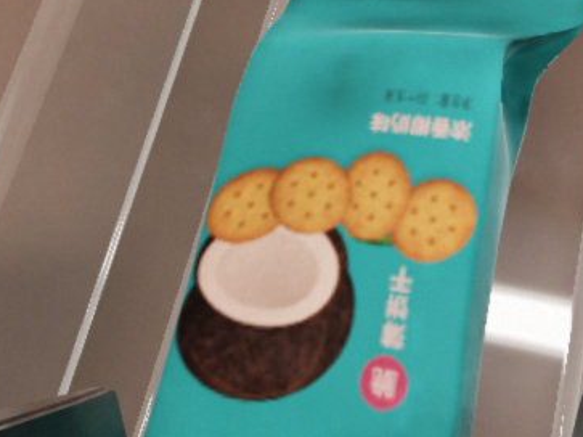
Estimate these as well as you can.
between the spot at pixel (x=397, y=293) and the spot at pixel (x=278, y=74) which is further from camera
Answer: Of the spot at pixel (x=397, y=293) and the spot at pixel (x=278, y=74), the one sitting further away is the spot at pixel (x=278, y=74).
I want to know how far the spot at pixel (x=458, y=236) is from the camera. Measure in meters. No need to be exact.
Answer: The spot at pixel (x=458, y=236) appears at a camera distance of 0.13 m.
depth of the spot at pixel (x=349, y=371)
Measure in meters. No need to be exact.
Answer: Along the camera's viewing axis, the spot at pixel (x=349, y=371) is 0.12 m out.
